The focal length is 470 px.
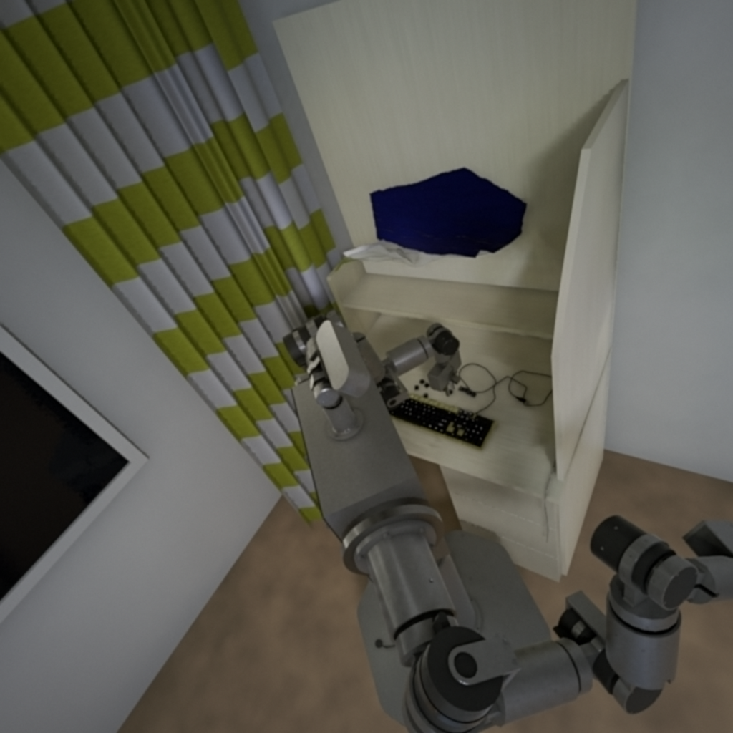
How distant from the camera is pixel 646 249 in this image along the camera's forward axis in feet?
4.753

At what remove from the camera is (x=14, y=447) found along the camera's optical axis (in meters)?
1.500

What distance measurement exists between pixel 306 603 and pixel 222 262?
1.569m

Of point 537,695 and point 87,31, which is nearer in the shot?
point 537,695

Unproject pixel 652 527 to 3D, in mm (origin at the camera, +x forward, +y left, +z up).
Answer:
(1952, -1186, -670)

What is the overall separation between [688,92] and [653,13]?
197 millimetres

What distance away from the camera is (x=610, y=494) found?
6.880ft

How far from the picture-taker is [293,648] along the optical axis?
6.729ft

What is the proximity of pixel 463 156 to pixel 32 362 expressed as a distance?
1.498 m

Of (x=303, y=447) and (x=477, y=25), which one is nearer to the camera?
(x=477, y=25)

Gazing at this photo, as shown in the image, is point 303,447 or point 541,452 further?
point 303,447

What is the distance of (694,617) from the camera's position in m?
1.707

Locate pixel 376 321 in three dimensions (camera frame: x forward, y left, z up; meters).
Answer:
(2.232, -0.046, 0.216)

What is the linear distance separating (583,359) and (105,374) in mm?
1600

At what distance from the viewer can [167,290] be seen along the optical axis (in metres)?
1.518

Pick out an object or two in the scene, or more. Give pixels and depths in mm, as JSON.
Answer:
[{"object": "keyboard", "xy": [426, 411], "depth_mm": 1740}]

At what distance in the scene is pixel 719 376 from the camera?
64.75 inches

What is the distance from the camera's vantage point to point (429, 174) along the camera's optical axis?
1.570 metres
